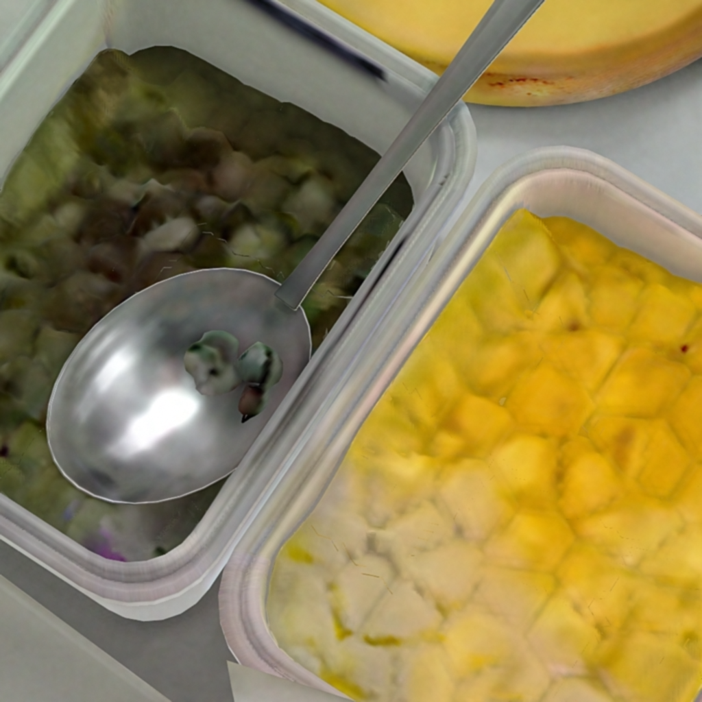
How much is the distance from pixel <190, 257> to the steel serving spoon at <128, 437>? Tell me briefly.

0.085 m or so.

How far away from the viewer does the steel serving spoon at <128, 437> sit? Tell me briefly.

Its depth is about 0.876 m.

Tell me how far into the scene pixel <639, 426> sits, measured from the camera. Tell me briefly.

It's about 0.879 m away.

